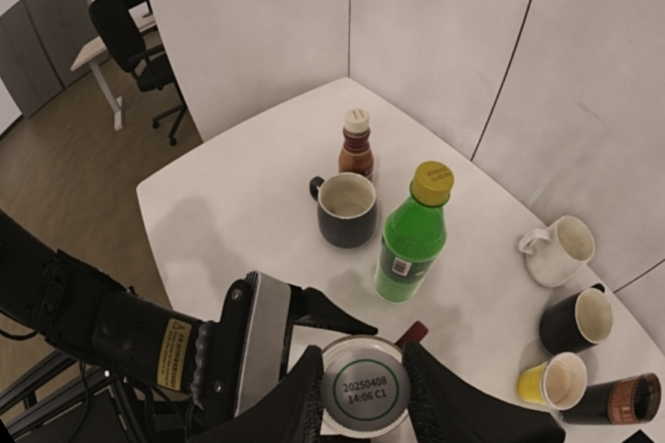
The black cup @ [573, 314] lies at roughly 28.8 cm from the camera.
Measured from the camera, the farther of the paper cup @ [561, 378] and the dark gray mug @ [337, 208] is the dark gray mug.
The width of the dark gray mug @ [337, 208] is 8.6 cm.
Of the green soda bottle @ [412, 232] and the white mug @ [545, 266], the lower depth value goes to the green soda bottle.
